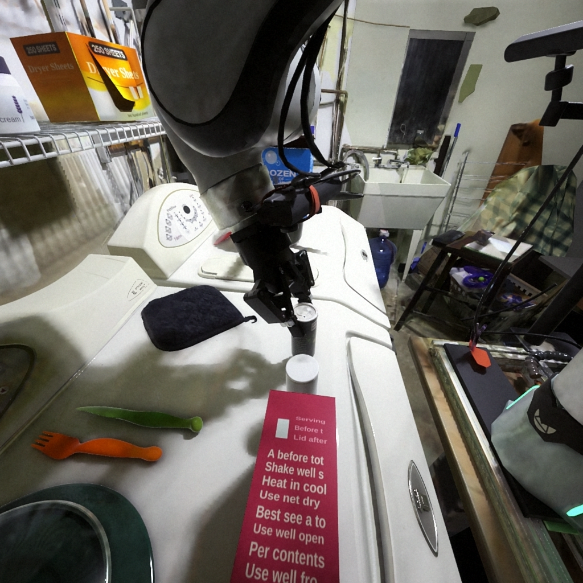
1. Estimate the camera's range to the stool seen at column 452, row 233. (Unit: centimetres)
144.7 centimetres
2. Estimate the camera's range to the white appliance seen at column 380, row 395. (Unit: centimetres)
43.6 centimetres
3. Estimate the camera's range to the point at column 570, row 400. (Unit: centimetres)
31.5 centimetres
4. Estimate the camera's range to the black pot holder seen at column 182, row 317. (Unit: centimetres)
49.5 centimetres
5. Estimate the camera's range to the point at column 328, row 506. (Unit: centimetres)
18.4 centimetres
